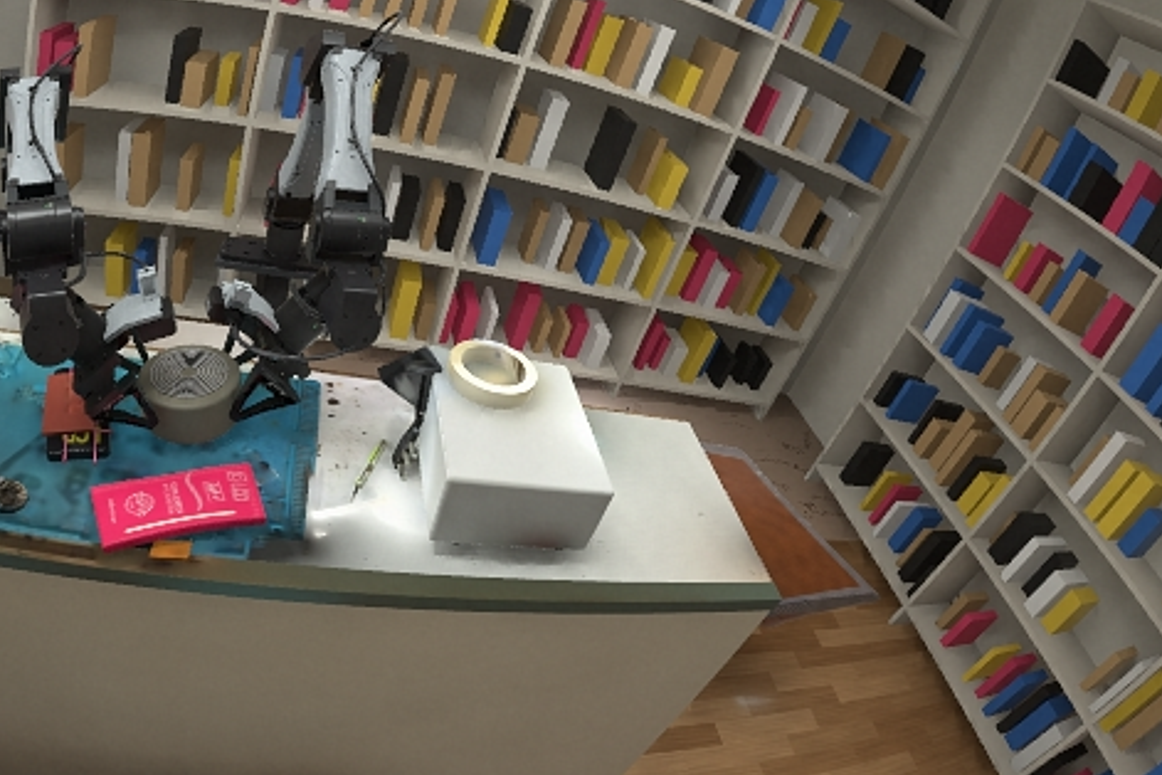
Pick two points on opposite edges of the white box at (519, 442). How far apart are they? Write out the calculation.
Actual size ≈ 19.8 cm
Endpoints: (422, 473), (586, 421)
Apparent size = √((586 - 422)² + (473 - 421)²) = 172 px
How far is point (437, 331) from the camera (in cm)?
226.1
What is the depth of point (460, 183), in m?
2.164
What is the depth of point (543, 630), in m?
0.780
